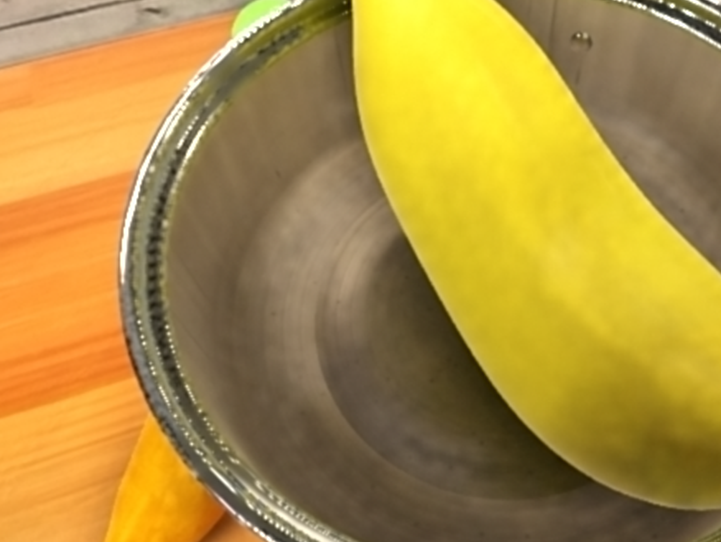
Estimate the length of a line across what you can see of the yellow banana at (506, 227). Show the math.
Physical span ≈ 3.0 cm
Edges: (432, 286), (608, 148)
Span in pixels = √((608 - 432)² + (286 - 148)²) = 224 px
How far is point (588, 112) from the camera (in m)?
0.141
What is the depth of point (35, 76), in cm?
22.8
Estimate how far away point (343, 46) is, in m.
0.125
